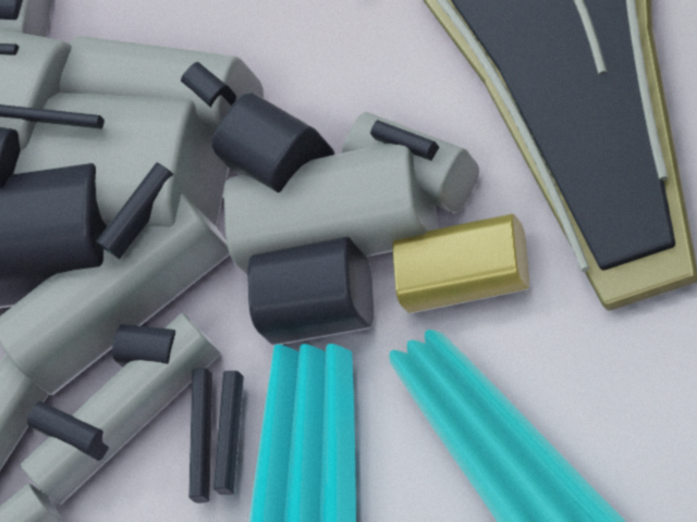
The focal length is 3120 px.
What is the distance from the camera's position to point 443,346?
1.762ft

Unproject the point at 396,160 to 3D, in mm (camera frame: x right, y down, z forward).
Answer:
(8, -18, 545)

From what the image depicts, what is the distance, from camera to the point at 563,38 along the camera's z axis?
0.555 metres

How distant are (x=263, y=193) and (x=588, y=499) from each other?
83 mm

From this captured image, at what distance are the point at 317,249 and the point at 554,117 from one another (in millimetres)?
48

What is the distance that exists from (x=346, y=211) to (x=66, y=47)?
0.065m

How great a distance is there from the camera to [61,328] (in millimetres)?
555

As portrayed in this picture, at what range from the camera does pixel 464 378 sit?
1.753ft

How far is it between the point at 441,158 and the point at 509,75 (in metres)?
0.022

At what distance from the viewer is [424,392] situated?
535 mm

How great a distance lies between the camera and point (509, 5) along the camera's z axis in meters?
0.561

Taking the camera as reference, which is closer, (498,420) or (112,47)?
(498,420)

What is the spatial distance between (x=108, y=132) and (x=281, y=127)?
0.109ft

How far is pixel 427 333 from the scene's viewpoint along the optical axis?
1.769ft

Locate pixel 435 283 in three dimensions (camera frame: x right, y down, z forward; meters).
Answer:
(0.015, 0.004, 0.541)

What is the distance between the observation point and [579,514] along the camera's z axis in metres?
0.519

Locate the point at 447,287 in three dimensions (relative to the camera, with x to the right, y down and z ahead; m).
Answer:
(0.017, 0.005, 0.541)

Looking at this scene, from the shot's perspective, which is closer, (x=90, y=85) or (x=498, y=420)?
(x=498, y=420)

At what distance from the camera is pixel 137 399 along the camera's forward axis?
21.72 inches

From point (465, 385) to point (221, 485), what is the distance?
0.152 feet
